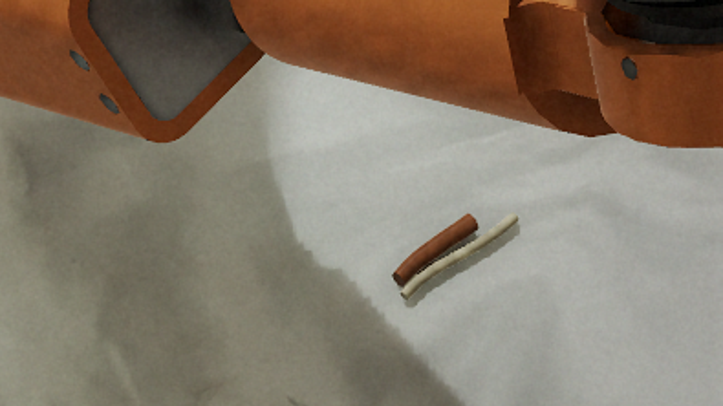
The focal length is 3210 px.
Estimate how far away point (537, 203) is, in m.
0.756
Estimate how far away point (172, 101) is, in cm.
61.2
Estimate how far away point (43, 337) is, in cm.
74.5
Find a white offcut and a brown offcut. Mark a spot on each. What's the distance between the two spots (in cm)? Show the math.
White offcut: at (409, 289), depth: about 74.5 cm
Brown offcut: at (438, 244), depth: about 74.8 cm
Gap across the image: about 1.3 cm
Depth gap = 74.8 - 74.5 = 0.3 cm
Total distance = sqrt(gap across the image^2 + depth gap^2) = sqrt(1.3^2 + 0.3^2) = 1.3 cm
